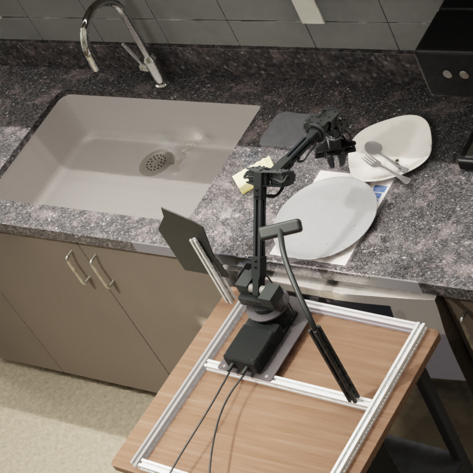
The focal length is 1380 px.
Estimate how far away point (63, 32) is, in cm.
411.6
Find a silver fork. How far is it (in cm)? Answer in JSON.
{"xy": [379, 164], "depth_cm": 334.2}
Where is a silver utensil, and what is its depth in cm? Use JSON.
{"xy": [374, 145], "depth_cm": 340.1}
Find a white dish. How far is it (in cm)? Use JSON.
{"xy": [414, 148], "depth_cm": 334.1}
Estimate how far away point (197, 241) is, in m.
3.14
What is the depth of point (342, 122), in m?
3.22
